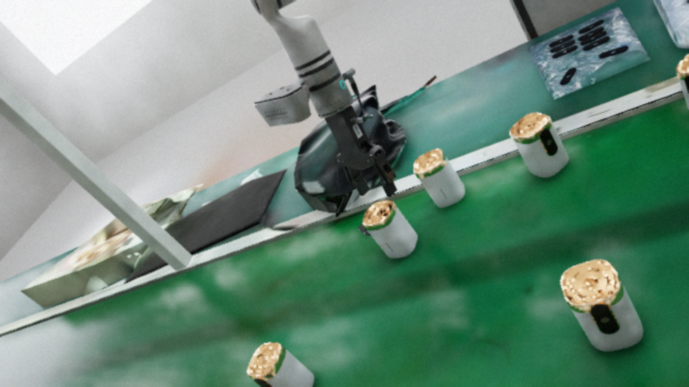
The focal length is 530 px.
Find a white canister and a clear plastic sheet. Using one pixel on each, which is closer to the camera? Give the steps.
White canister: at (440, 174), depth ≈ 76.6 cm
Clear plastic sheet: at (614, 25), depth ≈ 87.7 cm
Comparison: 76.6 < 87.7
Closer to the camera: white canister
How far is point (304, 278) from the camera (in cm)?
88.3
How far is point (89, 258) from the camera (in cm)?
136.3
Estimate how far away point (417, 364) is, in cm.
61.8
